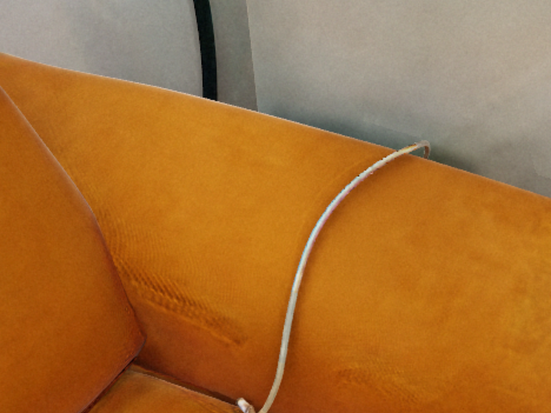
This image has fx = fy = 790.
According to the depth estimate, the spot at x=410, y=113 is 27.7 inches from the camera.
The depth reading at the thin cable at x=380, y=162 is 24.3 inches.
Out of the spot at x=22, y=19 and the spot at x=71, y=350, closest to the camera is the spot at x=71, y=350.
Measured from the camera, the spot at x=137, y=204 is 26.0 inches away.
